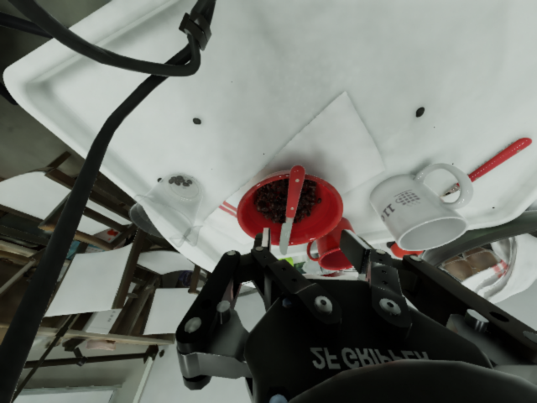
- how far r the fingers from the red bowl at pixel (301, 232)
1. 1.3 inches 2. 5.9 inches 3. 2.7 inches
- 2. 5.9 inches
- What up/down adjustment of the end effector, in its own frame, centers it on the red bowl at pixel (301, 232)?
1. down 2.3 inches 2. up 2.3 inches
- 1. down 2.3 inches
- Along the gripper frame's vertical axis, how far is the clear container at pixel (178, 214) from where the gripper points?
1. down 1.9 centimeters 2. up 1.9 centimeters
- 1. down 1.9 centimeters
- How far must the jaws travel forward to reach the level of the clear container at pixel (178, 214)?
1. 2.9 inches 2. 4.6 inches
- 2. 4.6 inches
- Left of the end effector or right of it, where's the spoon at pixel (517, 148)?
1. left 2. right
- 2. right
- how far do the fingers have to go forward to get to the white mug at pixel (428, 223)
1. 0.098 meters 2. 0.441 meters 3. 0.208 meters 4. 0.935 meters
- 1. 0.098 meters
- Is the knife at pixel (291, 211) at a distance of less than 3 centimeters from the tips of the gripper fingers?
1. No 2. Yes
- 1. No
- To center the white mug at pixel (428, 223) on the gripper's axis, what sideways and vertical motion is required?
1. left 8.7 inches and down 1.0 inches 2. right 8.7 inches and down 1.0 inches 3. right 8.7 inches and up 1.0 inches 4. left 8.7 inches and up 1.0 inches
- 2. right 8.7 inches and down 1.0 inches
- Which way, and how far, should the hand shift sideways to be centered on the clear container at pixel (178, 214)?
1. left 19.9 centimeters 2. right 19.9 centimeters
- 1. left 19.9 centimeters
